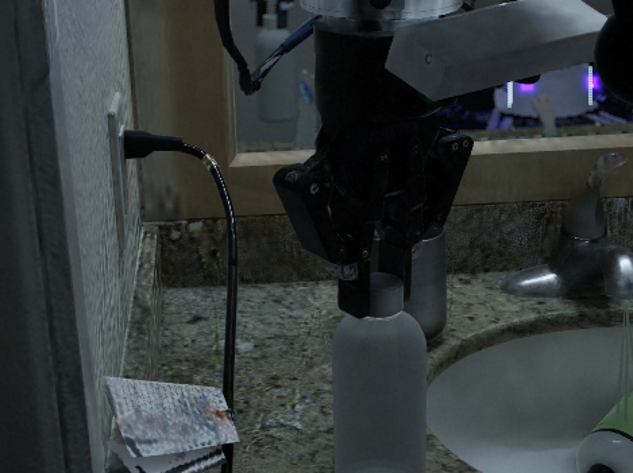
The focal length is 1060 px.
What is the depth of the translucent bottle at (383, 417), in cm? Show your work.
True span ≈ 5.7 cm
Edge pixels: (333, 417), (426, 417)
Span in the image = 426 - 333 = 93 px
Depth = focal length · true span / span in the image = 1060 · 5.7 / 93 = 65.0 cm
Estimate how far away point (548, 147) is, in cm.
111.0
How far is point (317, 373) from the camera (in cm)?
96.4
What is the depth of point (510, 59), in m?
0.505
